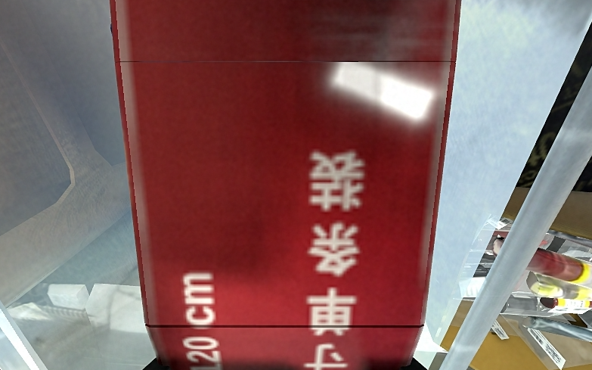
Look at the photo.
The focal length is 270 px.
point (521, 194) / the paint tube packet @ (577, 277) distance (millimeters) = 108
nearer to lens (point (327, 125) / the paint tube packet @ (577, 277)) = point (327, 125)
point-to-point distance point (565, 206)–point (327, 125) (millimeters) = 447
dist point (260, 84) to point (162, 348) (millimeters) = 61
point (521, 194) depth value (millimeters) = 373
